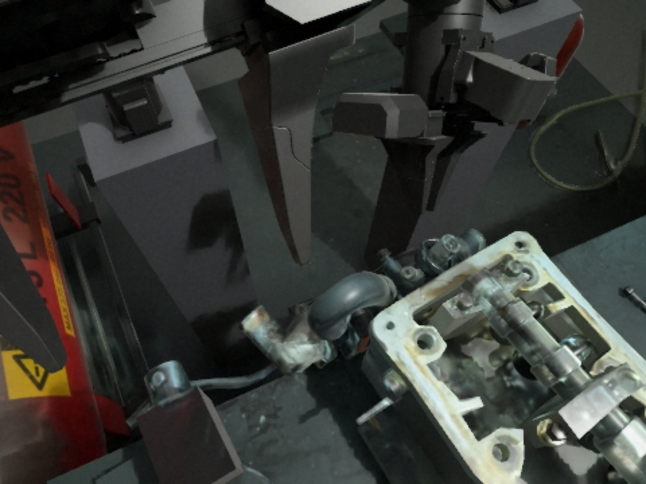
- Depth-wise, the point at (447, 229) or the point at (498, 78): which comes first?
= point at (498, 78)
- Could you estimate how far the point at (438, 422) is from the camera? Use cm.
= 30.8
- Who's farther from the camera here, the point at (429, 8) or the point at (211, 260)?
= point at (211, 260)
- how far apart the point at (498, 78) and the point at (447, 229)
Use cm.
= 80.8
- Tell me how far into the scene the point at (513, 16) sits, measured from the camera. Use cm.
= 64.3
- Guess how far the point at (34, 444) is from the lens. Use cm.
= 71.3
